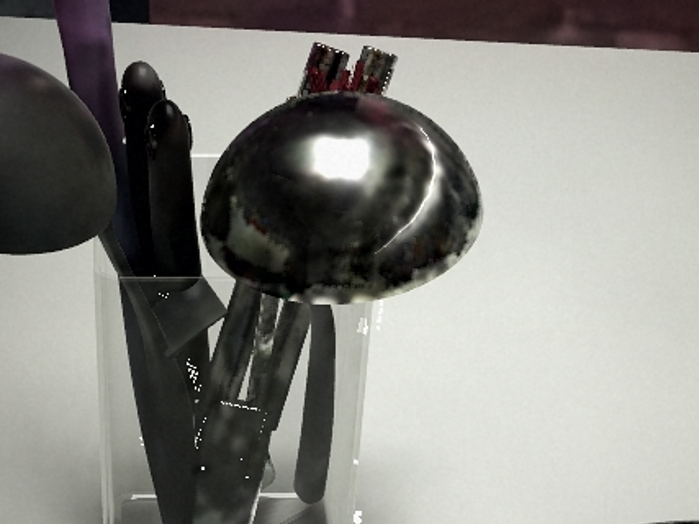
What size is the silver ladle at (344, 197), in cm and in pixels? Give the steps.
Real size: about 8.6 cm
Opposite edges: (202, 197), (482, 197)
Apparent size = 482 - 202 = 280 px
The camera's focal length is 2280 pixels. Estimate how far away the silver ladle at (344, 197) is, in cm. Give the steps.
Depth = focal length * real size / apparent size = 2280 * 8.6 / 280 = 70.0 cm
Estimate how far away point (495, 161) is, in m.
1.294
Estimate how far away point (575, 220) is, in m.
1.236
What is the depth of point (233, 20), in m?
1.539
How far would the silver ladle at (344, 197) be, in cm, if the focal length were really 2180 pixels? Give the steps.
Depth = focal length * real size / apparent size = 2180 * 8.6 / 280 = 67.0 cm
